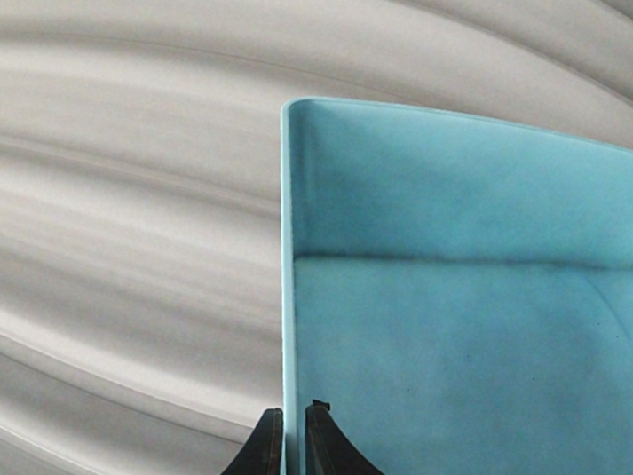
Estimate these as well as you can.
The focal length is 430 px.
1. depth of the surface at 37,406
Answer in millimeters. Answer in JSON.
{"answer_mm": 321}
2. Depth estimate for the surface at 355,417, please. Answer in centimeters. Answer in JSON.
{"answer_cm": 18.8}
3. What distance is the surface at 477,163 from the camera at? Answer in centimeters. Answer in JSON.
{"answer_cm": 22.1}
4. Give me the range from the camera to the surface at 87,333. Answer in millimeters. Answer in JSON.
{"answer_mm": 314}
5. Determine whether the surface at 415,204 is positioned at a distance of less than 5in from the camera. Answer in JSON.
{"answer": false}
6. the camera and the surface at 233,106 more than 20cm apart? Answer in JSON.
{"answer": true}
